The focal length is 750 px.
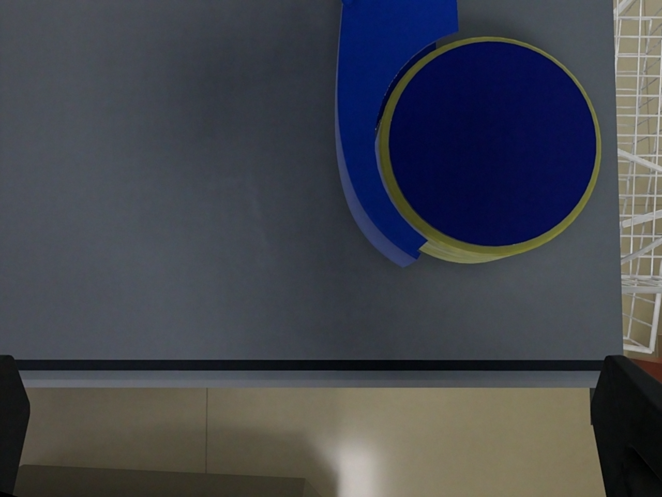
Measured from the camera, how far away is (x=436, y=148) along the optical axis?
28.9 centimetres

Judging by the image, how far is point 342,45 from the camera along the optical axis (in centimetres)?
29.1

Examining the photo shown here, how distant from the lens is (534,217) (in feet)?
0.943

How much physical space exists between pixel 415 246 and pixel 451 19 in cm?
8.9

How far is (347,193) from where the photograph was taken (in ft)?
1.040

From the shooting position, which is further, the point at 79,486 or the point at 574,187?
the point at 79,486

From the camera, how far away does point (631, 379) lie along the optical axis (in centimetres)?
11.6

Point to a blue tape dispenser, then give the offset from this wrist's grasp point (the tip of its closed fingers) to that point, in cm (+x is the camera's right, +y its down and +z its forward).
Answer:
(451, 146), offset (5.0, -6.2, 15.9)

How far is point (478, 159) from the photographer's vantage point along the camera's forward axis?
289 mm

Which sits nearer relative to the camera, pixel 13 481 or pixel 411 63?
pixel 13 481

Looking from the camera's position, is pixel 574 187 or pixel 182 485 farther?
pixel 182 485

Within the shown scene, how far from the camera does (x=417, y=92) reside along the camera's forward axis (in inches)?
11.45

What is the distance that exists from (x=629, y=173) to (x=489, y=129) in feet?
2.691

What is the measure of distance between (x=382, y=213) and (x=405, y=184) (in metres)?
0.015

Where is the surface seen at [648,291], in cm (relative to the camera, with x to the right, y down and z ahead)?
(30.6, 4.1, 72.4)

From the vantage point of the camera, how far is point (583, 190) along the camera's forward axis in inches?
11.35

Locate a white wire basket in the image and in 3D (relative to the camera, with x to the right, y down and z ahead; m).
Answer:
[656,215], at (0.391, -0.040, 0.904)

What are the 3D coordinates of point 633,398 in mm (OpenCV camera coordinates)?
(46, 23, 115)

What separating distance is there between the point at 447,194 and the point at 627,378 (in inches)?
6.92
